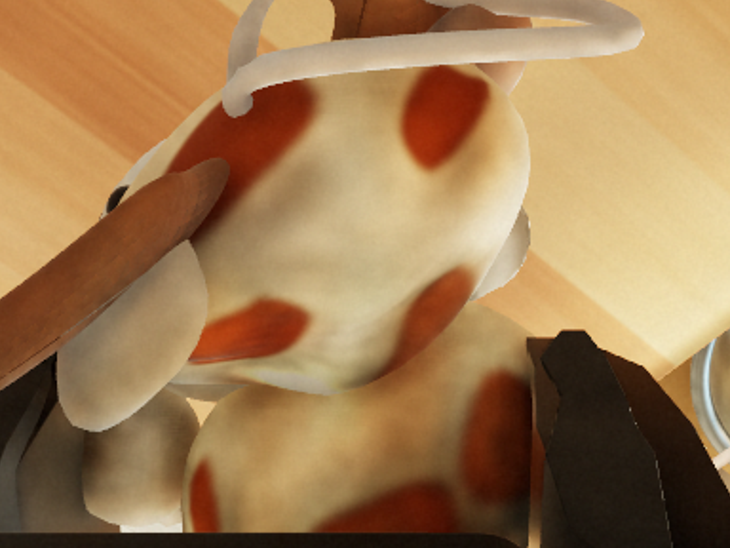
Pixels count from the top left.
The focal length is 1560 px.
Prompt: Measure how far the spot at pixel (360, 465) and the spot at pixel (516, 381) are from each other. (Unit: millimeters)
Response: 17 mm

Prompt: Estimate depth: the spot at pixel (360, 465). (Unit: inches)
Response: 4.7 in

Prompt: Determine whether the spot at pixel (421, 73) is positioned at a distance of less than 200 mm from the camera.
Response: Yes

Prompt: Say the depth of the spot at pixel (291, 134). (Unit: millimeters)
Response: 105 mm

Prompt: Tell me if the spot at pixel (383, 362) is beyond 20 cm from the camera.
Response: No

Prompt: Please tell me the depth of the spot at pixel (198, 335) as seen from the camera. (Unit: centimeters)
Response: 10.5 cm

